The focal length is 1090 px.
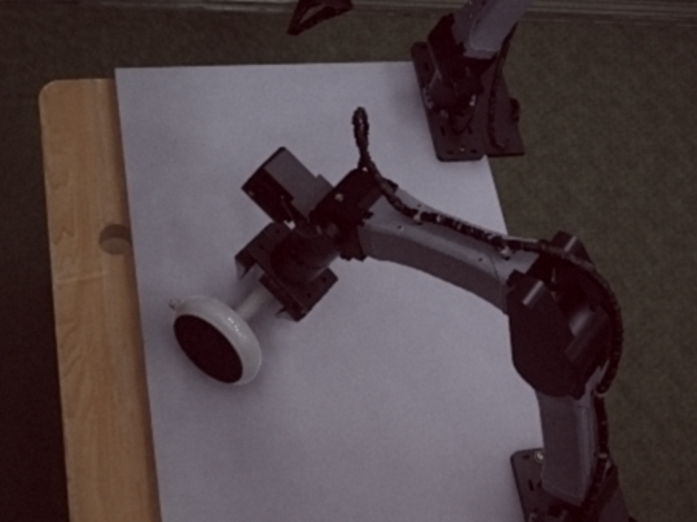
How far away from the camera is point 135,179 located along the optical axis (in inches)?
55.33

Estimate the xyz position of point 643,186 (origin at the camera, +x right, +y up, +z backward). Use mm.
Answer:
(619, 157, -2302)

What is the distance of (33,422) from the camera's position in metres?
1.808

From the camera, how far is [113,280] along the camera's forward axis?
4.453ft

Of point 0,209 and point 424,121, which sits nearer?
point 424,121

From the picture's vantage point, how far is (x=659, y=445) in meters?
2.028

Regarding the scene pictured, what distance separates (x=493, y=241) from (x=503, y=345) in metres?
0.440

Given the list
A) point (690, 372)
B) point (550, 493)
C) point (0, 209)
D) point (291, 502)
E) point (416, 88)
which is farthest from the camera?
point (690, 372)

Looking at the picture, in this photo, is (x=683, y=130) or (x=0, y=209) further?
(x=683, y=130)

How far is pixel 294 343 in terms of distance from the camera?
1.344 m

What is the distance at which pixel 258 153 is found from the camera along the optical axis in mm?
1462

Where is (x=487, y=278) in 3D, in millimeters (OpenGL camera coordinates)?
(126, -16, -988)

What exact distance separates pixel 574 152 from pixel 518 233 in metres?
0.253

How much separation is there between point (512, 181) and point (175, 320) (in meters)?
1.146

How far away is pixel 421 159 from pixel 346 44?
0.872 m

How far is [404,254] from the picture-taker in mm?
1051

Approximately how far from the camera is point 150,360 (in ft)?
4.252
